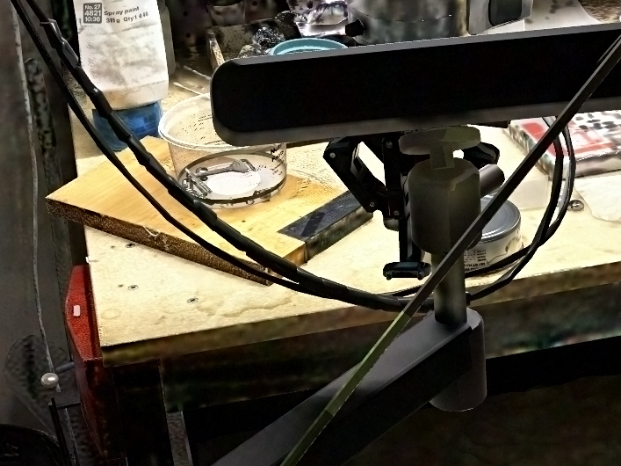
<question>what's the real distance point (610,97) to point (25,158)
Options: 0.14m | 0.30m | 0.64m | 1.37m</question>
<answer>1.37m</answer>
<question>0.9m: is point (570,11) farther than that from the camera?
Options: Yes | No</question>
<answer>Yes</answer>
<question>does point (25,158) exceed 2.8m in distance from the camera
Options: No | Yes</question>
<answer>No</answer>
